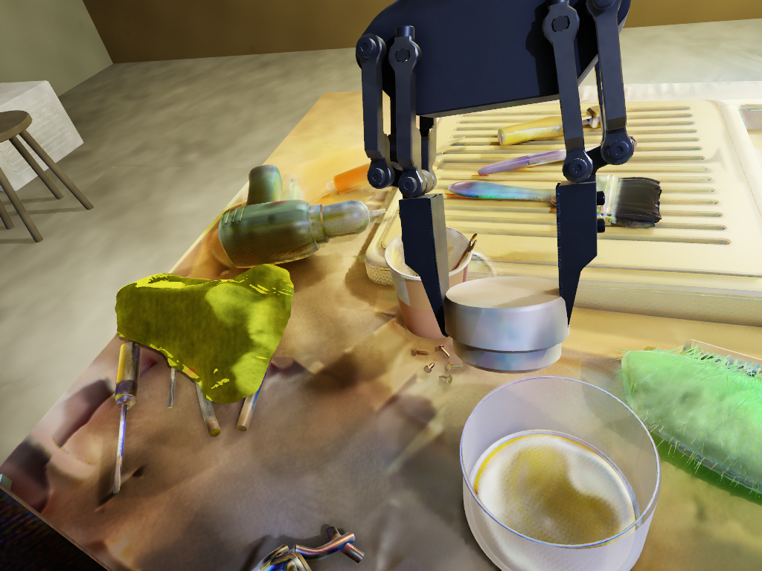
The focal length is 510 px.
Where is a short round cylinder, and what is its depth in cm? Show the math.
Position in the image: (496, 309)
Edge pixels: (445, 328), (567, 322)
Span in the image = sqrt((567 - 445)^2 + (328 - 322)^2) = 122 px
Actual span ≈ 4.7 cm
Depth = focal length * actual span / span in the image = 510 * 4.7 / 122 = 19.6 cm
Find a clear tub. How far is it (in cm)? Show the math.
Position in the image: (569, 476)
Edge pixels: (462, 472), (662, 472)
Span in the image = 662 - 462 = 200 px
Actual span ≈ 12.7 cm
Depth = focal length * actual span / span in the image = 510 * 12.7 / 200 = 32.4 cm
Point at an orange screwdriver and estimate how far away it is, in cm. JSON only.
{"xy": [341, 180], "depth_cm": 66.0}
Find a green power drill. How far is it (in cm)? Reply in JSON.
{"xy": [265, 233], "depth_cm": 54.0}
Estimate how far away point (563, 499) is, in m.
0.341
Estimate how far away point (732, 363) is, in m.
0.362
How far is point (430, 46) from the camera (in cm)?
17.9
